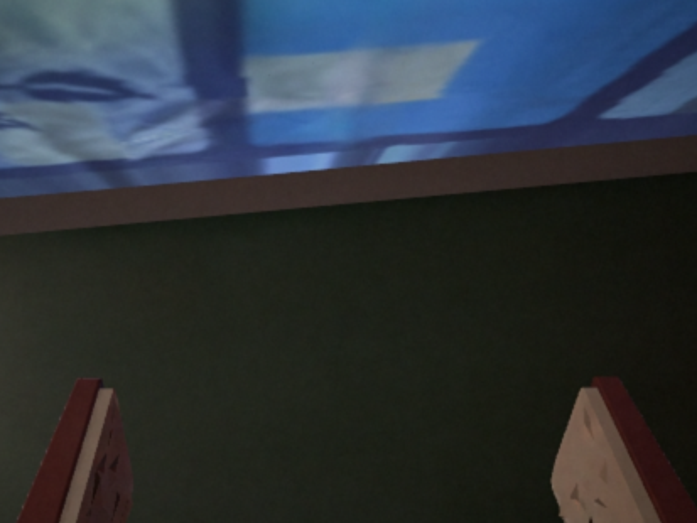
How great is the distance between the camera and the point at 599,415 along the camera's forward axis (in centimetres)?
10.1

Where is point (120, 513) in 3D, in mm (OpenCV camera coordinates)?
(-34, 37, 103)

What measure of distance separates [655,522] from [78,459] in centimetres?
7.1

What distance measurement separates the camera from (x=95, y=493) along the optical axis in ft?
0.292

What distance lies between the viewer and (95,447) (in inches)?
3.60

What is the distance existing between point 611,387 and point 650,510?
0.063ft

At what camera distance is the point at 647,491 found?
0.299ft

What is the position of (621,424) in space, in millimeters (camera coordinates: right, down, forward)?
(36, 22, 99)

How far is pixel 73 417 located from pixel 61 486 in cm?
1.1

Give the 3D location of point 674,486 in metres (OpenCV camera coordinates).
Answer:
(0.040, 0.028, 0.091)

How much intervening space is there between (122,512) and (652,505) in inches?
2.84

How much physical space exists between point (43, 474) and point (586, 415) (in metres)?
0.073

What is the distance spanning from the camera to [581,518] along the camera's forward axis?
105mm

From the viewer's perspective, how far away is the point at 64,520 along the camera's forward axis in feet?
0.272

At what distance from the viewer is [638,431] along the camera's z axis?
98mm

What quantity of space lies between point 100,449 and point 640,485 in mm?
69

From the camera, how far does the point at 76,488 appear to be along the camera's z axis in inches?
3.40

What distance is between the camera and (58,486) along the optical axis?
86mm
